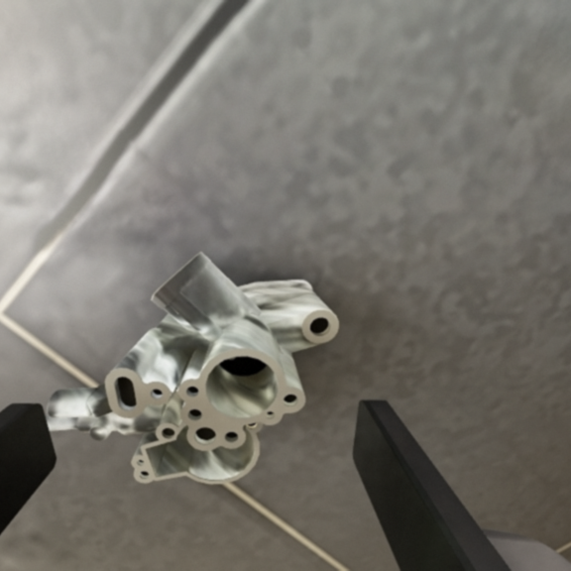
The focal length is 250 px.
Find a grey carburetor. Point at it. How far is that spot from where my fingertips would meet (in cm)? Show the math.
Where the fingertips would meet: at (210, 401), depth ≈ 8.4 cm
Grey carburetor: at (229, 346), depth ≈ 8.1 cm
Forward = object depth − fingertip depth = 8.1 − 8.4 = -0.3 cm
Right of the fingertips ≈ 0.7 cm
Down from the fingertips ≈ -1.9 cm
Straight-line distance = √(forward² + right² + down²) = √((-0.3)² + 0.7² + (-1.9)²) = 2.0 cm
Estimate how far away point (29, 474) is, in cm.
6.4
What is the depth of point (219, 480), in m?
0.11
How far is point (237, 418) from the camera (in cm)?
8.5
